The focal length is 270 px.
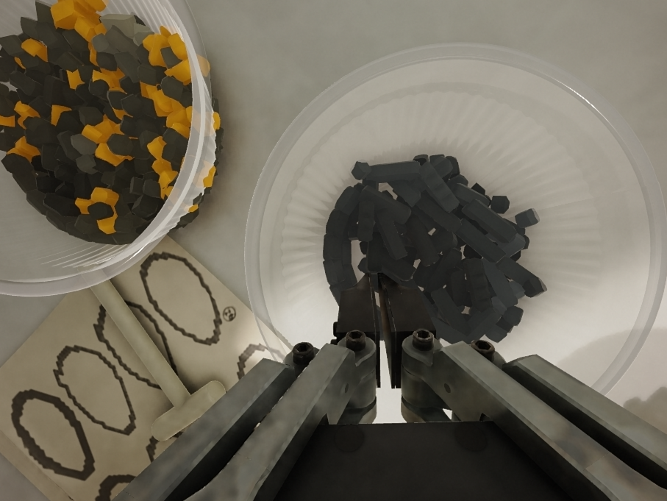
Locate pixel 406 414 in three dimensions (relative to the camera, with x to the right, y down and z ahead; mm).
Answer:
(20, 43, 70)

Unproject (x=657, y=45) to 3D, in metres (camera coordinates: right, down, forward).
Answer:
(0.167, -0.105, 0.131)

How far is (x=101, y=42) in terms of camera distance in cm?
13.4

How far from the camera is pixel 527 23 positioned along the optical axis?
0.452ft

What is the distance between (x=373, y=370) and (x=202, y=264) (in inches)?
5.16

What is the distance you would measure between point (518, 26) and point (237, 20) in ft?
0.493

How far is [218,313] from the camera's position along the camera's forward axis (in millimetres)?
161

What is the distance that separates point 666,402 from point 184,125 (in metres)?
0.298

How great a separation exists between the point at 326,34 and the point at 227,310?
16.2 centimetres

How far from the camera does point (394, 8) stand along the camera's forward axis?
14.5 cm

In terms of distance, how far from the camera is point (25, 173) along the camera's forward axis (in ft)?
0.470

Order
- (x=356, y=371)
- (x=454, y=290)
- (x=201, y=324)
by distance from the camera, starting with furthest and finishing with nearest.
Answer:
(x=201, y=324) > (x=454, y=290) > (x=356, y=371)

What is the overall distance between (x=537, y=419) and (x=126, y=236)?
175 millimetres

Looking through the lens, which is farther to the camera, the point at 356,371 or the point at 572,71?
the point at 572,71

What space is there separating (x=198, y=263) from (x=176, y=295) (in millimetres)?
24

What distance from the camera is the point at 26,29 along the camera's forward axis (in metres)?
0.139

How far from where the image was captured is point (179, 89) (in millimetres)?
131

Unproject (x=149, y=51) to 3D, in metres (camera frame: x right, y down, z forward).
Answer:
(-0.085, -0.093, 0.134)

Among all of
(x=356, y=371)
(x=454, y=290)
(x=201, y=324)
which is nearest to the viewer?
(x=356, y=371)

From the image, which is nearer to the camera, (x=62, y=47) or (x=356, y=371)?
(x=356, y=371)

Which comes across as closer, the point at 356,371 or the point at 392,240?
the point at 356,371

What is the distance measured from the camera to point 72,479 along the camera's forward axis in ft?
0.579

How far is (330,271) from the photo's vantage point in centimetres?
14.0
